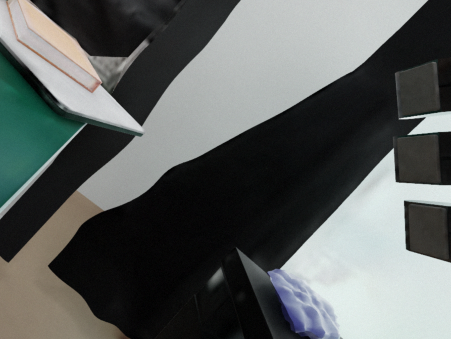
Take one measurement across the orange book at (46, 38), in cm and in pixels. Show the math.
Physical span: about 23.5 cm
Edge pixels: (8, 9), (101, 82)
Span in the image = sqrt((101 - 8)^2 + (82 - 9)^2) = 118 px
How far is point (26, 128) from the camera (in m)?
0.345
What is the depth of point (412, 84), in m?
0.176
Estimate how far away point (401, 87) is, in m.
0.182
